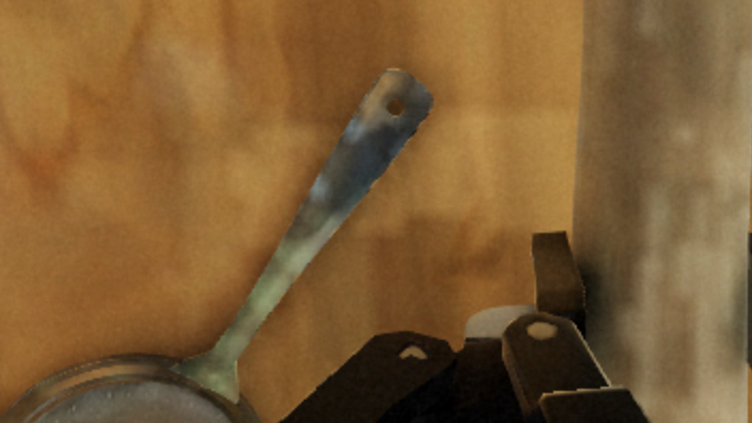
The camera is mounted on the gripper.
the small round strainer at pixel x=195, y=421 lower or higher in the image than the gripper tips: Lower.
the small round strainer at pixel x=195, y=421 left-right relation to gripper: Left.
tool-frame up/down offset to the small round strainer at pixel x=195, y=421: Down: 67 mm.
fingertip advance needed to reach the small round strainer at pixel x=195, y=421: 46 mm.
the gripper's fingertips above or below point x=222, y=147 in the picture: Below.
